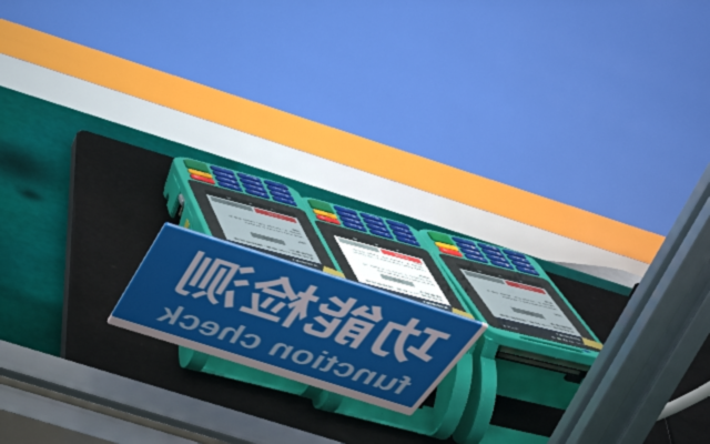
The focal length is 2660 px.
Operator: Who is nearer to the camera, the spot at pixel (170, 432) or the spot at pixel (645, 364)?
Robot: The spot at pixel (170, 432)
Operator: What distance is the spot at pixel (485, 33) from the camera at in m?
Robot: 3.38 meters
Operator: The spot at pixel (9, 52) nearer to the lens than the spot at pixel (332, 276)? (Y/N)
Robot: N
